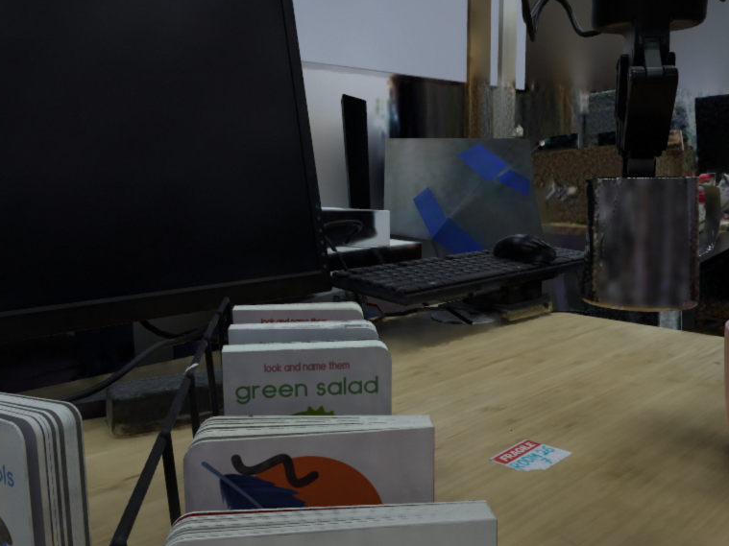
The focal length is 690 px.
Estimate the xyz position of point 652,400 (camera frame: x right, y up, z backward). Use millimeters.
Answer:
(245, -109, -587)

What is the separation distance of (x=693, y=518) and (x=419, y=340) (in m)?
0.44

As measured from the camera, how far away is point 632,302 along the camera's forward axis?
0.44m

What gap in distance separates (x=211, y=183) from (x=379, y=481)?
47.0 cm

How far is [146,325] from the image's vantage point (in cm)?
64.3

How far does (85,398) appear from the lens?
22.18 inches

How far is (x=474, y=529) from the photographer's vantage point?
0.18 metres

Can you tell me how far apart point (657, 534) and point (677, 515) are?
0.03 m

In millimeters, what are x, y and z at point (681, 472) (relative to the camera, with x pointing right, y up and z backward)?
(206, -130, -447)

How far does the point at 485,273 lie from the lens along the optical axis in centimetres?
84.7

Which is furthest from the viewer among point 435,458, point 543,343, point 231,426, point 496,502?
point 543,343

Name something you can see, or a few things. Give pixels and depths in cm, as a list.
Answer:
- computer mouse (538,252): 92.1 cm
- metal container (662,268): 43.2 cm
- black keyboard (428,287): 76.5 cm

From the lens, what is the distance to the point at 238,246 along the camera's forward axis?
680 mm

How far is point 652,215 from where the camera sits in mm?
430

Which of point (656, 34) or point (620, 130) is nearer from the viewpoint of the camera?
point (656, 34)

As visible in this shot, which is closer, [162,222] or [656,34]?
[656,34]

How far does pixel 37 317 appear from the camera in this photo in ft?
1.80

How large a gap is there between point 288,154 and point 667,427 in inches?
17.49
